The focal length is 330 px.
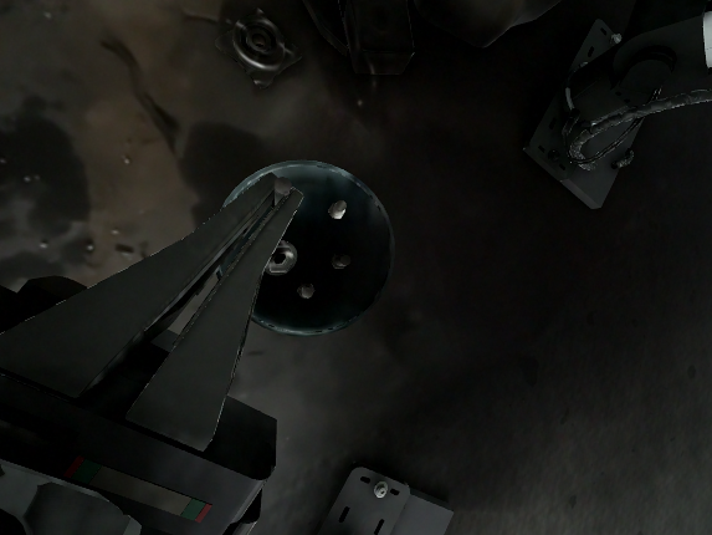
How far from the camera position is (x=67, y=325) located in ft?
0.288

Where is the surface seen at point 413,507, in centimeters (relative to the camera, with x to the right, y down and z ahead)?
(6.3, 25.0, 34.3)

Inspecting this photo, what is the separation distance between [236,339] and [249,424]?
48mm

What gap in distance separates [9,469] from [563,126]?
46.8 cm

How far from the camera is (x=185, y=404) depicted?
0.092 m

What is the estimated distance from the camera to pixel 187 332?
0.317 ft

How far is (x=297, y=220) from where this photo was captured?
0.190 m

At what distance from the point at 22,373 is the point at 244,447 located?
0.055 metres

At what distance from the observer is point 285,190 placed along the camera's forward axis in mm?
111

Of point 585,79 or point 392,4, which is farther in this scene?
point 585,79

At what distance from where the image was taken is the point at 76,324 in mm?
89

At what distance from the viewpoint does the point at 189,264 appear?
0.331 feet

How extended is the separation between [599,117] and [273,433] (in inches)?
17.65

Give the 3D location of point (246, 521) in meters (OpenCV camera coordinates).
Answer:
(-0.029, 0.071, 0.098)

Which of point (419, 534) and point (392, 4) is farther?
point (419, 534)

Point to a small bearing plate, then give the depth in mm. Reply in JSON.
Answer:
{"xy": [260, 32], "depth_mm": 312}

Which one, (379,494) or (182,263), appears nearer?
(182,263)

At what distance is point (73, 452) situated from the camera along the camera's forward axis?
0.087 meters
